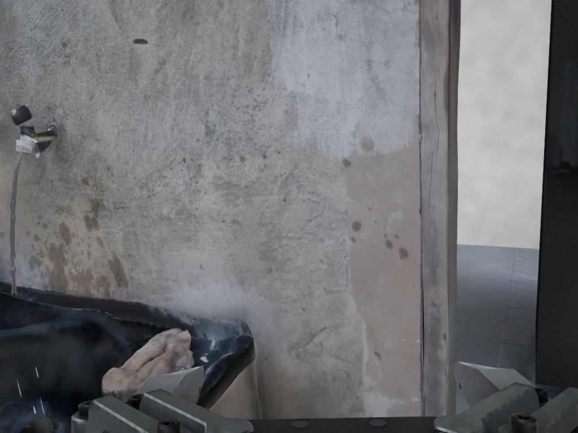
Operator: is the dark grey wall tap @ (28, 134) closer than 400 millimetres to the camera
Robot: No.
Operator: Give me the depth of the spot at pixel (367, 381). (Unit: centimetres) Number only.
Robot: 71.2
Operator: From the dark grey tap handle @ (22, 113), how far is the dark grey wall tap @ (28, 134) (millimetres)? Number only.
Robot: 33
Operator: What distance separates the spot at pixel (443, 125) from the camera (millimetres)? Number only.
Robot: 578
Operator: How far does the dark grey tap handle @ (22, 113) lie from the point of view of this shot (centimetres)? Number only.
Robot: 78.0
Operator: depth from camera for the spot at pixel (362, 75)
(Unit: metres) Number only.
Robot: 0.603
